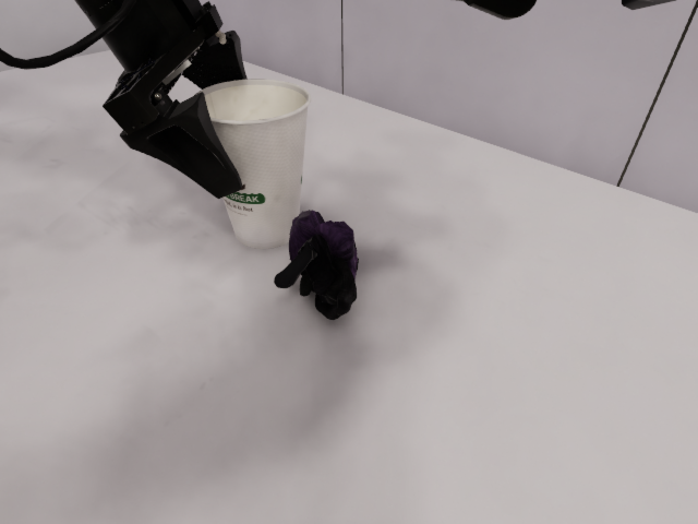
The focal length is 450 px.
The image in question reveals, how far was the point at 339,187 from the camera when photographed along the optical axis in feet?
1.501

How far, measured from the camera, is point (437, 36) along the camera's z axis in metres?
0.530

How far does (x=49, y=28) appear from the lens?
741mm

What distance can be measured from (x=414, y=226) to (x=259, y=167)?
0.157 meters

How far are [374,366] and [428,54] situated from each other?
424 mm

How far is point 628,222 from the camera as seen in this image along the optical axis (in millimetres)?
418

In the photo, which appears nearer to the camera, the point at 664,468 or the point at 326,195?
the point at 664,468

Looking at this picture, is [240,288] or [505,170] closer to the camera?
[240,288]

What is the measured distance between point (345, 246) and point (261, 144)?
0.297 feet

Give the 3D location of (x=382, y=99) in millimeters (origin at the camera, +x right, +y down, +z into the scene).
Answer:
(47, -229, 629)

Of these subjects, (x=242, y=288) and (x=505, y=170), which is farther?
(x=505, y=170)

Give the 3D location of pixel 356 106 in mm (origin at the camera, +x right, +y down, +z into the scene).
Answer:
(10, -220, 631)

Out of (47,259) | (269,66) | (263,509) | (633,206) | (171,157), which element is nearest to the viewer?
(263,509)

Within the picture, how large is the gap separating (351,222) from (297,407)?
19.5 centimetres

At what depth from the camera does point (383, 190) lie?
0.454 meters

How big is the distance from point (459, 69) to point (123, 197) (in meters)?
0.401

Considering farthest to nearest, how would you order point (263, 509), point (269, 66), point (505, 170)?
point (269, 66), point (505, 170), point (263, 509)

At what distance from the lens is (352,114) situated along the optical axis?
0.609 m

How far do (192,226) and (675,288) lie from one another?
0.402 meters

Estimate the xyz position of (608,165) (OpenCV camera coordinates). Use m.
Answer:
(0.274, -0.102, 0.470)

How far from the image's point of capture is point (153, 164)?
1.599ft

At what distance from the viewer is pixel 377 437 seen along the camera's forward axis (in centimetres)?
24.8

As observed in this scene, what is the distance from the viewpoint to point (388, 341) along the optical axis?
0.990 ft
